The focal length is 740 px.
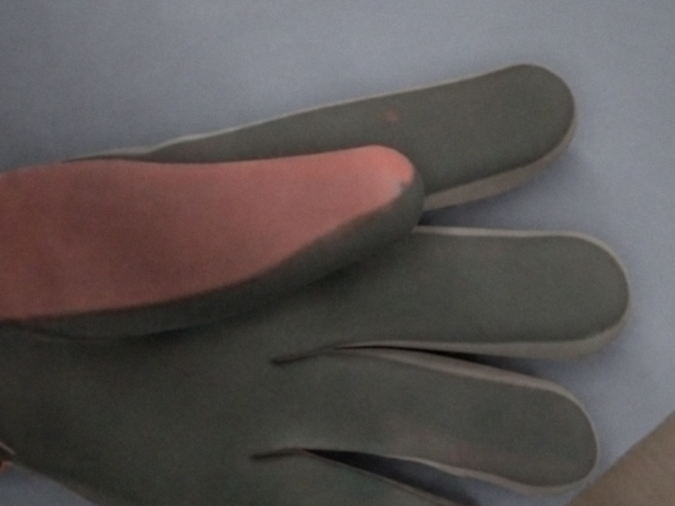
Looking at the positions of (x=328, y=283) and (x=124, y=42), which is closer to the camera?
(x=328, y=283)

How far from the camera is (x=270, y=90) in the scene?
0.632 ft

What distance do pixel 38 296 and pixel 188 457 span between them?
4.6 cm

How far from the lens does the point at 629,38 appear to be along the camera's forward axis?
16.8 cm

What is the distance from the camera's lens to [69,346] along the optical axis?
163 mm

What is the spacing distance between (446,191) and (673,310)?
5.8 centimetres

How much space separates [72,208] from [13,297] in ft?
0.087

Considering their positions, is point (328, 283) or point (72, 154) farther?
point (72, 154)

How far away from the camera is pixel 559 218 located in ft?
0.554

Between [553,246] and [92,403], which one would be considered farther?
[92,403]

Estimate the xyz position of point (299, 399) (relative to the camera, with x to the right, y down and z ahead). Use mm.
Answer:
(-8, 31, 155)

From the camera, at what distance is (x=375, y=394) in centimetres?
15.4

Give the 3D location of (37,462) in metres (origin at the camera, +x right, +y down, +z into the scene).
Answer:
(-0.067, 0.047, 0.167)

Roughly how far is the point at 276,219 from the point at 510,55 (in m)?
0.079

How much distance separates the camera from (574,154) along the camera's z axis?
0.169 metres

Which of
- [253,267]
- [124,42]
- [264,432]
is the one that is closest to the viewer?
[253,267]

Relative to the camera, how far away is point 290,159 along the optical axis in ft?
0.447

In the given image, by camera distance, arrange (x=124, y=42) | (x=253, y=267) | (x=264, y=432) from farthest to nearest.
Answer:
(x=124, y=42)
(x=264, y=432)
(x=253, y=267)

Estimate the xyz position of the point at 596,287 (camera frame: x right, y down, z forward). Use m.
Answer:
(0.048, 0.006, 0.135)

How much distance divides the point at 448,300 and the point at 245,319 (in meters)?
0.043

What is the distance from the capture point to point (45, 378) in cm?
16.4

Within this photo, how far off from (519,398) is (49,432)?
102 mm

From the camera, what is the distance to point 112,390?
16.1 centimetres
